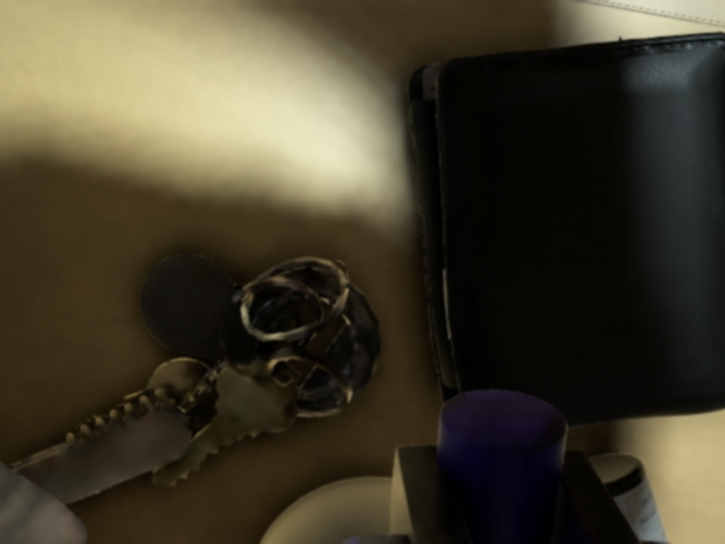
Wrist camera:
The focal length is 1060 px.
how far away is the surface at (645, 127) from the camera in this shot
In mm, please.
Maybe 292 mm.
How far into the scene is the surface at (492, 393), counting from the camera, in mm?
Roughly 163 mm from the viewpoint.
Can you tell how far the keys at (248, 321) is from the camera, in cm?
30.4 cm or so.
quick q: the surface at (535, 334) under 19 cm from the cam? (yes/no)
no
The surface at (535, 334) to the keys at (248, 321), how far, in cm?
It comes to 8.2 cm.
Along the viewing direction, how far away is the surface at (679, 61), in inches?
The surface at (679, 61) sits about 11.4 in away.
